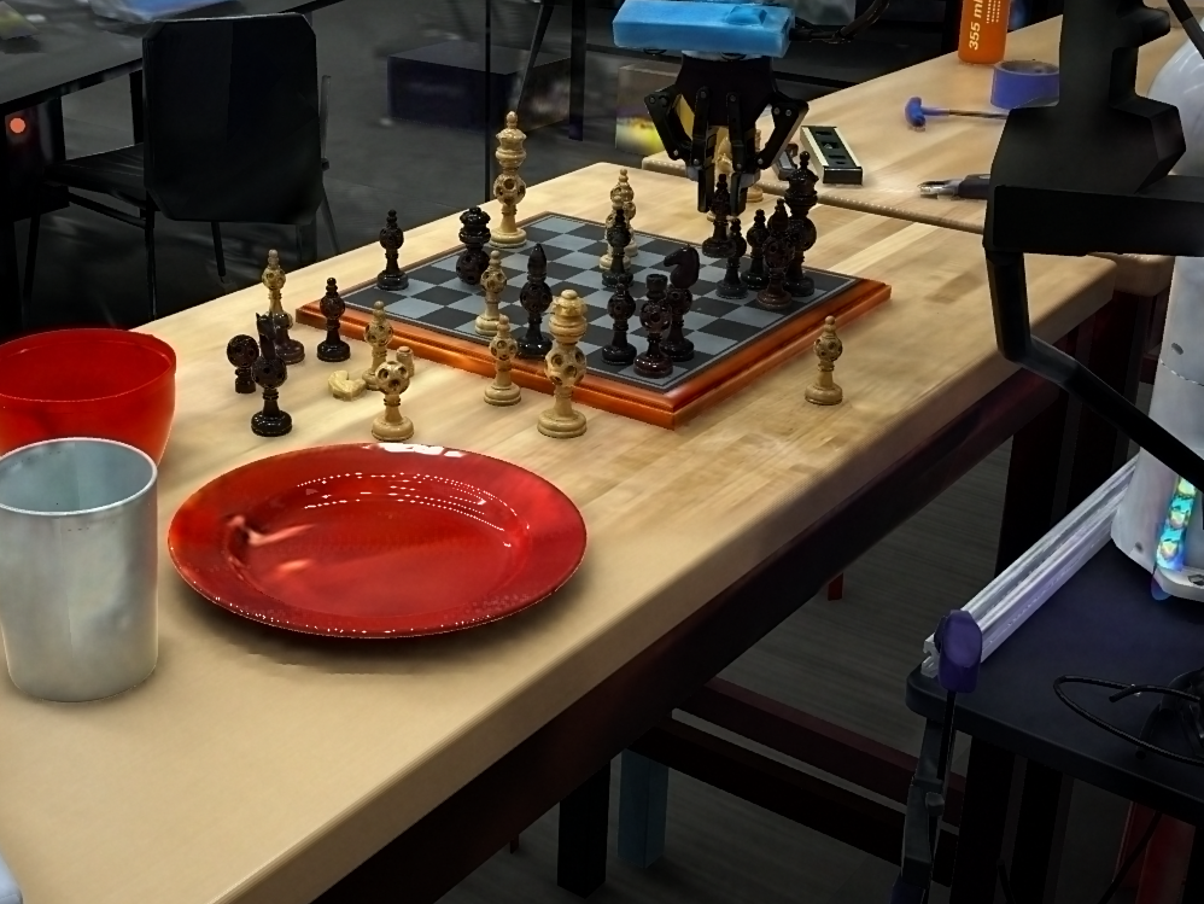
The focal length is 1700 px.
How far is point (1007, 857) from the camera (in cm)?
186.8
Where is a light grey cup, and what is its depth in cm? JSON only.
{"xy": [63, 529], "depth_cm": 86.6}
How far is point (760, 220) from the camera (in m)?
1.48
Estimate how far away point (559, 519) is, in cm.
106.9
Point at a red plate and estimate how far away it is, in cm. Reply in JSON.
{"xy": [301, 566], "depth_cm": 104.7}
